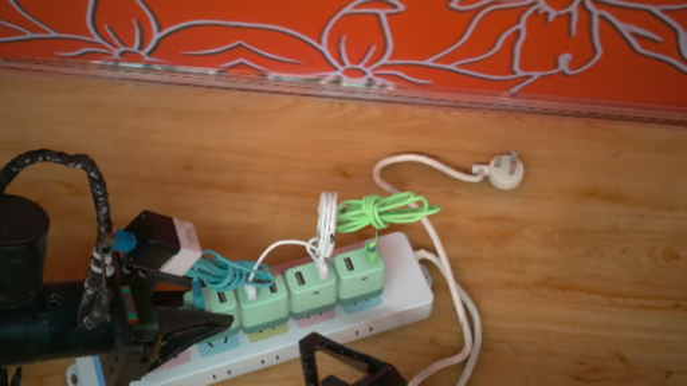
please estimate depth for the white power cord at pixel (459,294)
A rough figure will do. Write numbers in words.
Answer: ninety-three centimetres
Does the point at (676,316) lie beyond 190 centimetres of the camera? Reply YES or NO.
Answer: NO
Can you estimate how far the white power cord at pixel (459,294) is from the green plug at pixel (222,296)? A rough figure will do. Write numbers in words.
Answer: twenty-two centimetres
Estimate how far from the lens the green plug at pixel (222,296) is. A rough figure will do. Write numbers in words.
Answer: eighty-four centimetres
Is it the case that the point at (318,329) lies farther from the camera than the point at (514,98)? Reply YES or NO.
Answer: NO
